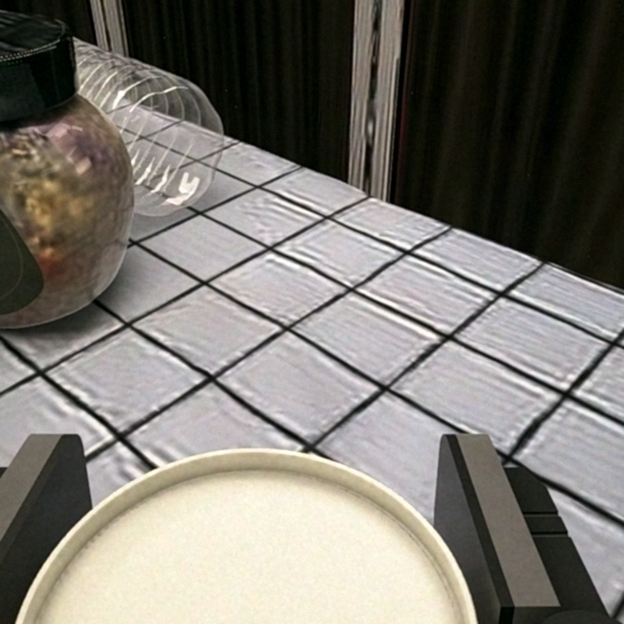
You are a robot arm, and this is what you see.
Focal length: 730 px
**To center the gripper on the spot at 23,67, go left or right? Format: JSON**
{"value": "left"}

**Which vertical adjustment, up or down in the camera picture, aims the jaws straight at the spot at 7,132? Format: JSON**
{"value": "up"}

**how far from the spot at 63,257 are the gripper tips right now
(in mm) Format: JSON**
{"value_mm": 160}

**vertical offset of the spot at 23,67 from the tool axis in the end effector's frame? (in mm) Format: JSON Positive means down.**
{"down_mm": -50}

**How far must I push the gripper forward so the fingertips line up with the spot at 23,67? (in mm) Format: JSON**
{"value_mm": 144}

